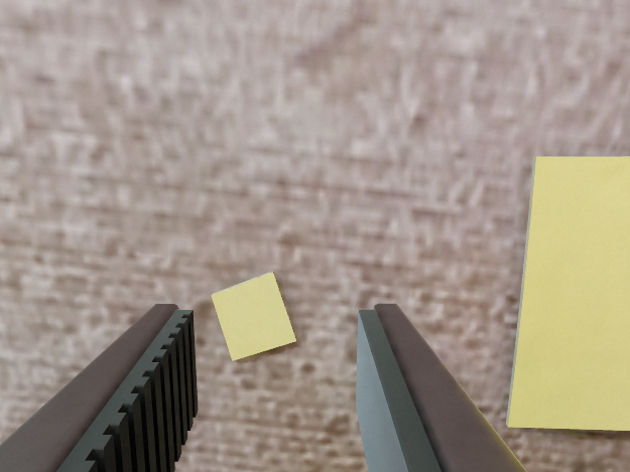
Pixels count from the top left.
depth from camera for the surface at (543, 306)
1. 6.9 inches
2. 4.7 inches
-> 2. 4.7 inches
Work out how far the surface at (10, 165) is from the camera's viewpoint.
1. 0.7 inches
2. 2.4 inches
3. 1.3 inches
4. 4.5 inches
-> 4. 4.5 inches
What's the z-distance of the surface at (492, 95) from the camera?
1. 4.4 inches
2. 8.2 inches
-> 1. 4.4 inches
From the surface at (10, 165), how far is the surface at (576, 181)?
1. 0.6 inches
2. 2.5 inches
3. 5.2 inches
4. 1.2 inches
-> 3. 5.2 inches
What is the distance between the camera and the surface at (368, 102)?
1. 4.4 inches
2. 6.4 inches
-> 1. 4.4 inches
distance from camera to the surface at (20, 236)?
1. 4.6 inches
2. 8.8 inches
-> 1. 4.6 inches
The surface at (338, 131) and the surface at (543, 306): distance?
1. 3.9 inches
2. 2.6 inches
3. 1.7 inches
4. 1.1 inches
-> 2. 2.6 inches
Quick one: depth of the surface at (576, 181)?
1. 4.5 inches
2. 2.1 inches
-> 1. 4.5 inches
